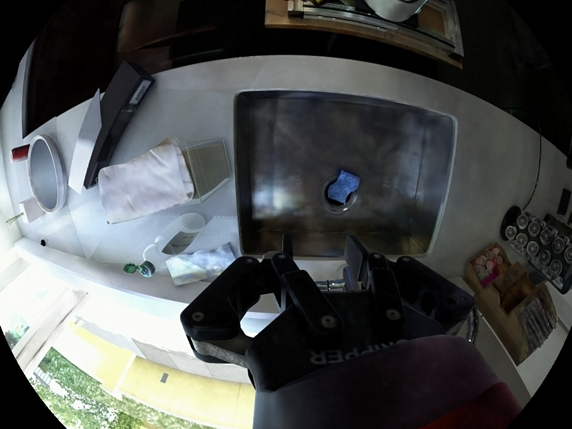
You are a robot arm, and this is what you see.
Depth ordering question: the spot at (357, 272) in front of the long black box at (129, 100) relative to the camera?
yes
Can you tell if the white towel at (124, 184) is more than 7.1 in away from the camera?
yes
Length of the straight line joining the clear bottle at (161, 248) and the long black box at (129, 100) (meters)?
0.357
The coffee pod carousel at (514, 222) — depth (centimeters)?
43.9
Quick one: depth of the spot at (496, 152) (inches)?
15.8
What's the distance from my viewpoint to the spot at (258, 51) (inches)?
40.3
